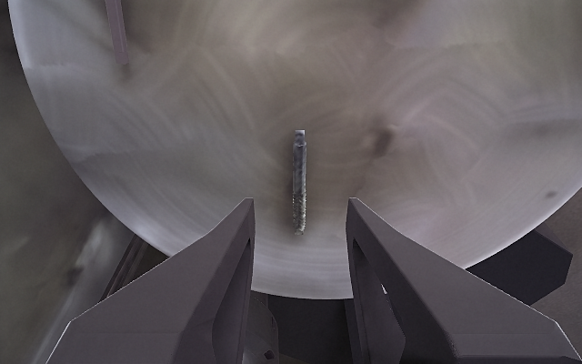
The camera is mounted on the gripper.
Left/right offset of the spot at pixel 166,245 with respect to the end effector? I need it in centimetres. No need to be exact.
For the spot at pixel 166,245: 6 centimetres to the left.
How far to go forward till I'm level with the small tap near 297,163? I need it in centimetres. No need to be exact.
The small tap near 297,163: 2 centimetres.
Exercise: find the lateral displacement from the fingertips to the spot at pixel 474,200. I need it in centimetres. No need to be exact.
Close to 8 centimetres to the right.
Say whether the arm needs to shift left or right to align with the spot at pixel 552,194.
Right, I think.
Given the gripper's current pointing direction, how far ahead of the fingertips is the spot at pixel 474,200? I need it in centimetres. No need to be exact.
The spot at pixel 474,200: 3 centimetres.
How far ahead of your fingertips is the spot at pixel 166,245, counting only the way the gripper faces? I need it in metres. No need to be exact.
0.03 metres forward.
